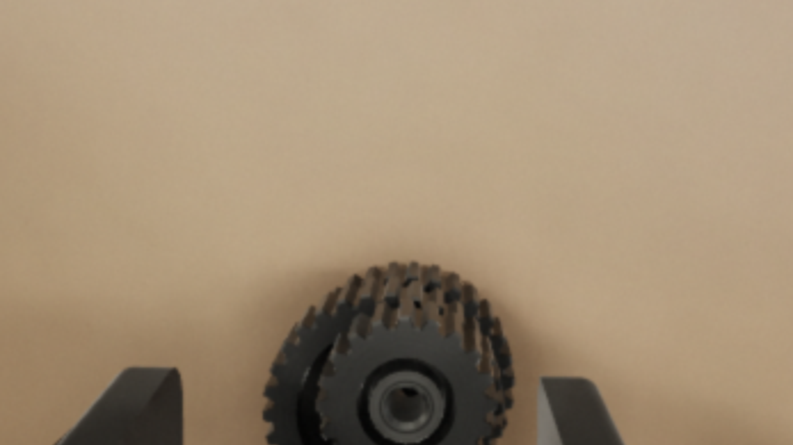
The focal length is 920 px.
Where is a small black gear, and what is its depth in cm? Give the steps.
Position in the image: (371, 352)
Opposite edges: (322, 386), (498, 405)
Apparent size = √((498 − 322)² + (405 − 386)²) = 177 px
Real size ≈ 2.2 cm
Depth = focal length × real size ÷ apparent size = 920 × 2.2 ÷ 177 = 11.4 cm
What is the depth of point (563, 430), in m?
0.087
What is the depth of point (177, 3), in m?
0.141
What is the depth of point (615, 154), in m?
0.142
